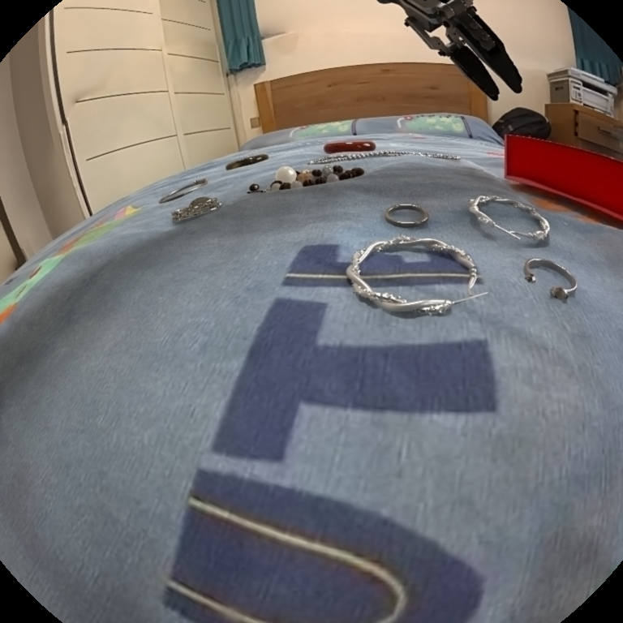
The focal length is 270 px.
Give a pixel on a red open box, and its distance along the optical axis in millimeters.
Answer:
(528, 162), 143 millimeters

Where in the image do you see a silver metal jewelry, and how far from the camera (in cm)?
(195,206), 20.1 cm

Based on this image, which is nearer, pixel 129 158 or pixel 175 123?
pixel 129 158

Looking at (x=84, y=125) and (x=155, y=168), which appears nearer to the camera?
(x=84, y=125)

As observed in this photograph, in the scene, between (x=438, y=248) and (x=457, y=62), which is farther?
(x=457, y=62)

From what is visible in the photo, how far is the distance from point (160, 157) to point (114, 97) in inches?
17.68

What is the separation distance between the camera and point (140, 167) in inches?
42.35

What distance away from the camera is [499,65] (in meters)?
0.096

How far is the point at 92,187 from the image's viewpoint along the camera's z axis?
2.785 ft

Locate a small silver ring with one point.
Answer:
(401,225)

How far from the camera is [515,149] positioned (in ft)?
0.488

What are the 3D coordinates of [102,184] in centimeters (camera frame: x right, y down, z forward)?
(-94.5, -57.4, 89.7)

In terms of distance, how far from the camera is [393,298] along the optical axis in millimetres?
65

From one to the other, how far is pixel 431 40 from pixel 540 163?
5.94 inches

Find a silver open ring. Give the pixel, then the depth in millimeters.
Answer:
(567,292), 55 millimeters

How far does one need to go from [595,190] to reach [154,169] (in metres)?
1.624

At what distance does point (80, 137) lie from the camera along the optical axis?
2.337ft

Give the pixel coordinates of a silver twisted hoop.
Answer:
(480, 218)

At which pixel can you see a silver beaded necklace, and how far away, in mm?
(352, 157), 254 mm

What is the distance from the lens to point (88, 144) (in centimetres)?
76.0

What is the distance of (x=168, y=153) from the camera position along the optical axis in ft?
4.007

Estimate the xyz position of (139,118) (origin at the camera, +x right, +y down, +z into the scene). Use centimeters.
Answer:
(-88.4, -99.7, 97.1)

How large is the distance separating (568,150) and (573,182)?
2.4 centimetres
